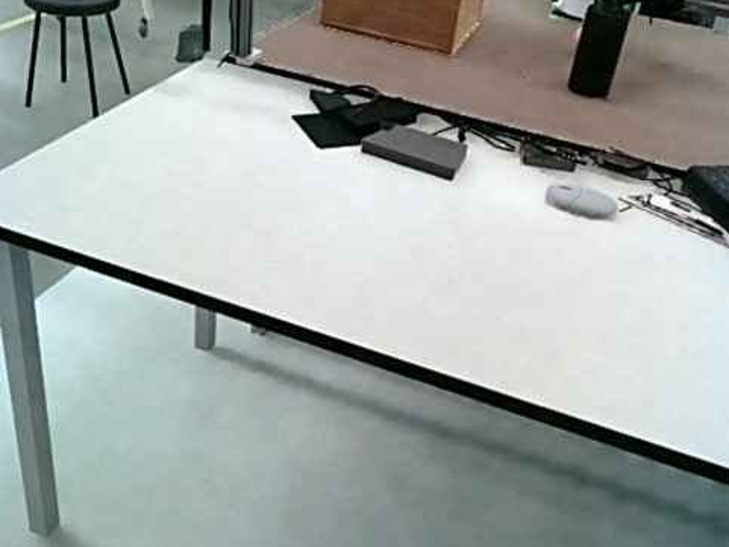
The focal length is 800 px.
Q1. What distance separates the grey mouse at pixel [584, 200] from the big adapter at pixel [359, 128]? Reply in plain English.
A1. Straight-line distance, the grey mouse at pixel [584, 200] to the big adapter at pixel [359, 128]: 0.43 meters.

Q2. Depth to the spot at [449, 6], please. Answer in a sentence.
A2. In camera coordinates, the spot at [449, 6] has a depth of 1.87 meters.

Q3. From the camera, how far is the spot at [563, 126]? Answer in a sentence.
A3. From the viewpoint of this photo, the spot at [563, 126] is 1.65 meters away.

